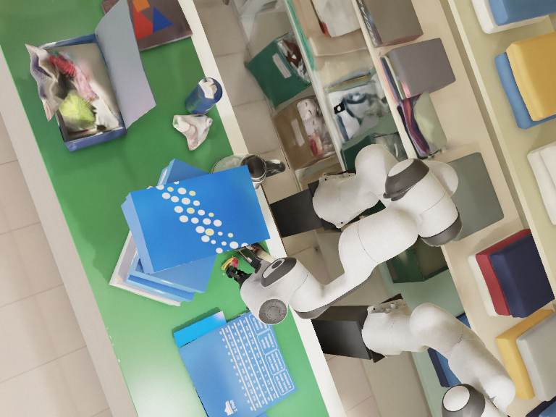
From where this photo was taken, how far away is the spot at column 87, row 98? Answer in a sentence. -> The spot at column 87, row 98 sits 1.55 m from the camera.
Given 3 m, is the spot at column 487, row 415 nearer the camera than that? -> Yes
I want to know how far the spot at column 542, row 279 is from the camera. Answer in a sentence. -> The spot at column 542, row 279 is at a depth of 2.14 m.
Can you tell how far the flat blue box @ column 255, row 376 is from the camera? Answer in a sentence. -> The distance between the lens and the flat blue box @ column 255, row 376 is 1.72 m.
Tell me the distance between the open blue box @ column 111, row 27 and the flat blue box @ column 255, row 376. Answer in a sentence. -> Between the open blue box @ column 111, row 27 and the flat blue box @ column 255, row 376, the distance is 1.14 m.
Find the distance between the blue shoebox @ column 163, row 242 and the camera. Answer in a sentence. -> From the viewpoint of this photo, the blue shoebox @ column 163, row 242 is 1.22 m away.
